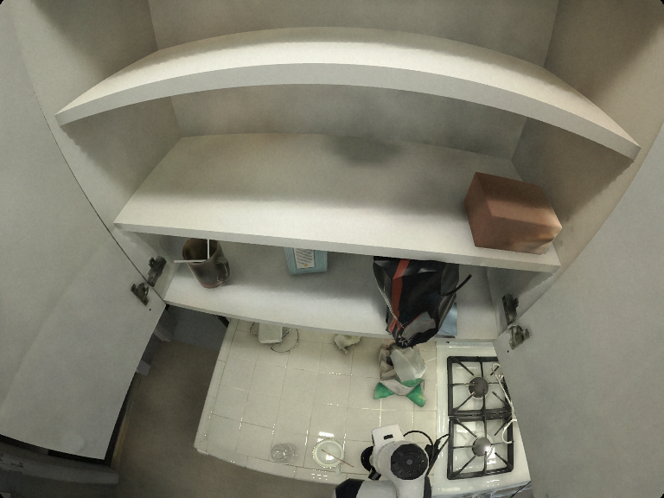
> which is deeper the white mug at 337,447 or the black bag at 430,296
The white mug
> Camera distance of the green grey cloth at 416,395? Measure in mm.
828 mm
> Depth estimate for the water bottle at 283,450, please. Measure in mm.
586 mm
> In the actual world, the white mug at 337,447 is how far from the water bottle at 283,450? Measure in mm.
224 mm
> Of the stove burner grate at 452,360 and the reddish-brown box at 509,217, which sits deeper in the scene?
The stove burner grate
> Report the depth value at point 301,180. Measure in mm.
425 mm
> Guess how far point 477,52 is from the lens. Measure in mm.
288 mm
